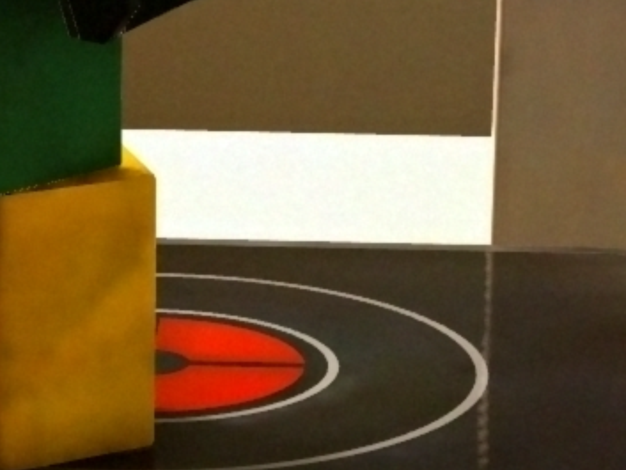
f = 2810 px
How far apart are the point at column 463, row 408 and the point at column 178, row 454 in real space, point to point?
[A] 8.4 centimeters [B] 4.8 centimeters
B
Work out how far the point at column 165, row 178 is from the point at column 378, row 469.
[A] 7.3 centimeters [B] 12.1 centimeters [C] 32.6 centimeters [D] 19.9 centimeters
D
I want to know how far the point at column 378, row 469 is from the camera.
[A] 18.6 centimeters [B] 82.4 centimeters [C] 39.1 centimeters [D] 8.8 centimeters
C
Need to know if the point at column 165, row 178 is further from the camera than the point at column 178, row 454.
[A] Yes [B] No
A
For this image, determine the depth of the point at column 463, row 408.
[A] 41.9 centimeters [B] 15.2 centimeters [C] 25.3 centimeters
A
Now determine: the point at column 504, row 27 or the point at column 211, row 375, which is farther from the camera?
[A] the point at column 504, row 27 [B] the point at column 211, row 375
A
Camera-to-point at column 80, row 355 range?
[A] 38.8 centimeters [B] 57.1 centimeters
A
